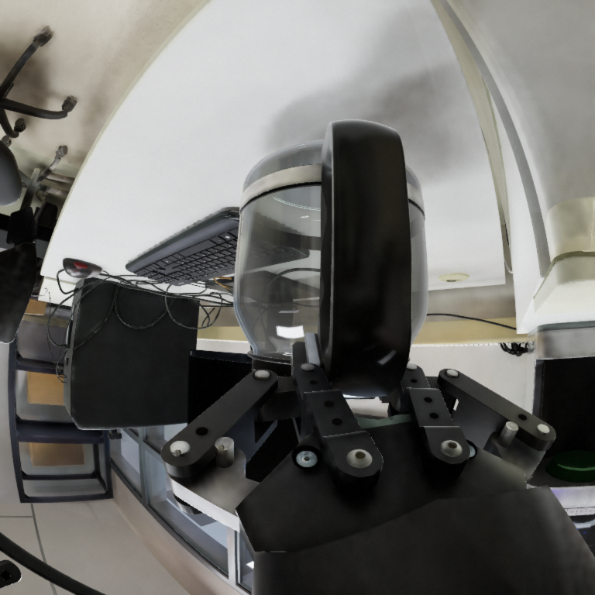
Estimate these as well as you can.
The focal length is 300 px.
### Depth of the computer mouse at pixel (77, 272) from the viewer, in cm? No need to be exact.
62 centimeters

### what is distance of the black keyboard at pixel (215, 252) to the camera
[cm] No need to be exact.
48 centimeters

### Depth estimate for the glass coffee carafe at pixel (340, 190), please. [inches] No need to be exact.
4 inches

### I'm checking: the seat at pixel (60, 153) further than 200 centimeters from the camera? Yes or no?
No

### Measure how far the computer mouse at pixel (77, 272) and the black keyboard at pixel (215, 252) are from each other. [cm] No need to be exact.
44 centimeters

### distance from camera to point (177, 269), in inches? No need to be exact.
23 inches

